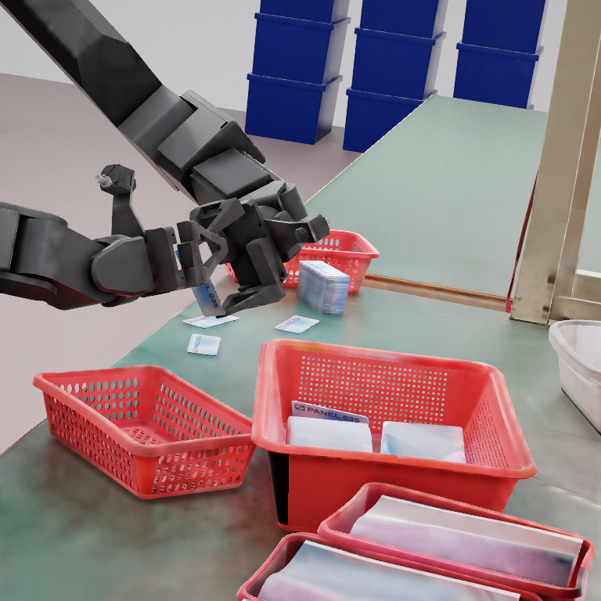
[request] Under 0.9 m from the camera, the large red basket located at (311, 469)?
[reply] No.
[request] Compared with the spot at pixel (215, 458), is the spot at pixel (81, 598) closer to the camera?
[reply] Yes.
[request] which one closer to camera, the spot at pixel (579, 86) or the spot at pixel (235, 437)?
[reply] spot at pixel (235, 437)
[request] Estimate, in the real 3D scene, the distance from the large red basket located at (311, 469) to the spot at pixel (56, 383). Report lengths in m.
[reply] 0.32
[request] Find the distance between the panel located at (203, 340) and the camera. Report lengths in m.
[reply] 2.09
